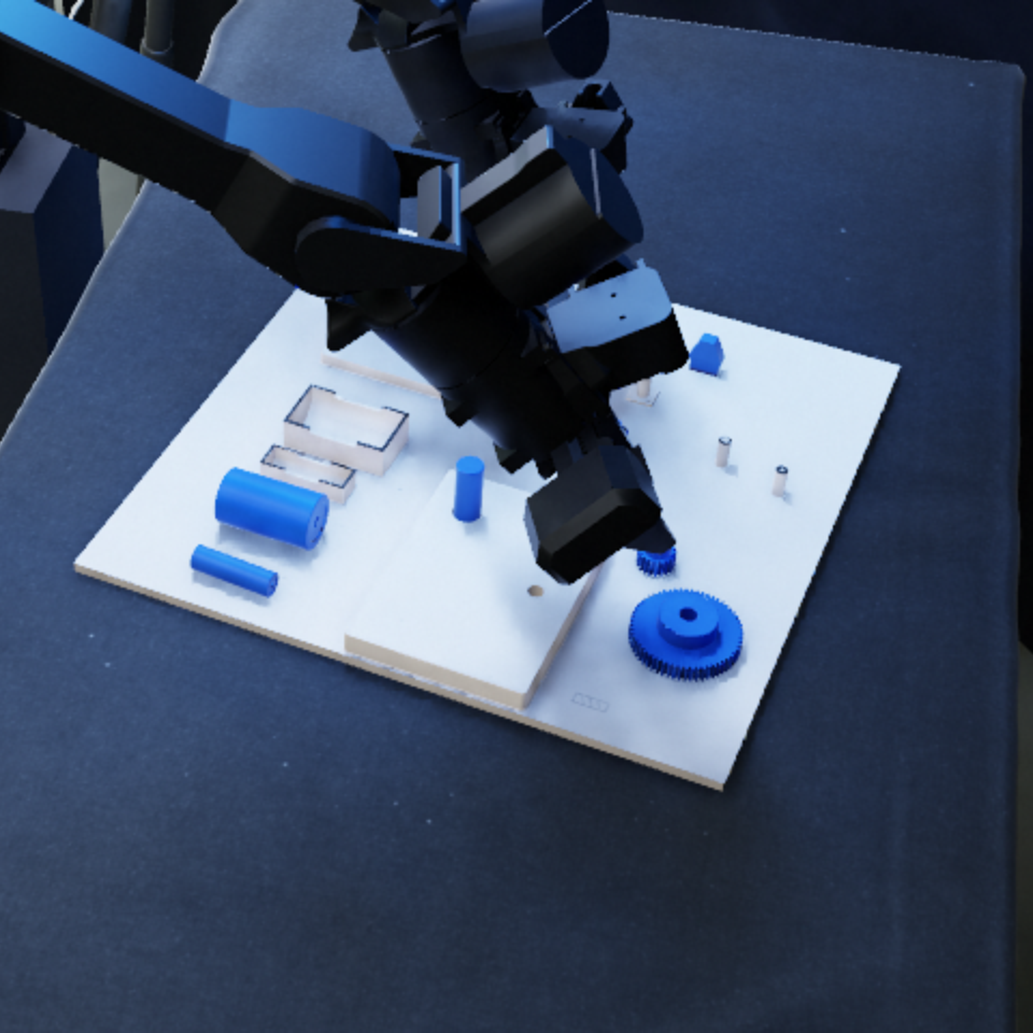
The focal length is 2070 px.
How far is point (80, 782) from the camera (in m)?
1.061
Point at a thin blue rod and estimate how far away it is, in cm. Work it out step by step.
Location: (203, 558)
Endpoints: (191, 554), (277, 587)
Apparent span = √((277 − 191)² + (587 − 554)²) = 92 px
Actual span ≈ 5.1 cm
Depth = focal length × actual span ÷ apparent span = 2070 × 5.1 ÷ 92 = 114.8 cm
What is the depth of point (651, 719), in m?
1.096
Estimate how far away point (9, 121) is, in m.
1.462
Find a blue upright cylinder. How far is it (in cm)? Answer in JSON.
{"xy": [463, 511], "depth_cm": 118.0}
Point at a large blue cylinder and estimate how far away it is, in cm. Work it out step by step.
Location: (276, 502)
Endpoints: (217, 491), (325, 525)
Apparent span = √((325 − 217)² + (525 − 491)²) = 113 px
Actual span ≈ 6.5 cm
Depth = focal length × actual span ÷ apparent span = 2070 × 6.5 ÷ 113 = 119.1 cm
